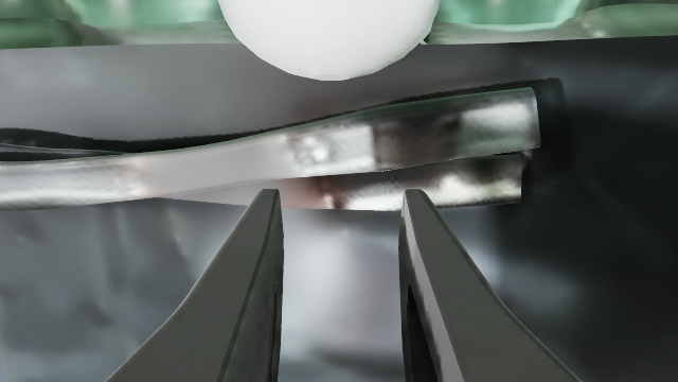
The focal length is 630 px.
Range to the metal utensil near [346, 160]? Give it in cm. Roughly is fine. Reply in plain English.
In this image, the depth of the metal utensil near [346, 160] is roughly 17 cm.

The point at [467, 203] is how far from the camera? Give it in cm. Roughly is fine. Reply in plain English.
Looking through the camera, the point at [467, 203] is about 20 cm away.

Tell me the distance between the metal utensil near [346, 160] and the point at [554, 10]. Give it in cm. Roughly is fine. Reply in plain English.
The point at [554, 10] lies at a distance from the metal utensil near [346, 160] of about 10 cm.

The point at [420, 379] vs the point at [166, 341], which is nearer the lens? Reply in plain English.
Of the point at [420, 379] and the point at [166, 341], nearest the camera position is the point at [166, 341].

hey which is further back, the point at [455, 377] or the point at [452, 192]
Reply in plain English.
Ranking the point at [455, 377] and the point at [452, 192] by depth, the farther comes out as the point at [452, 192].

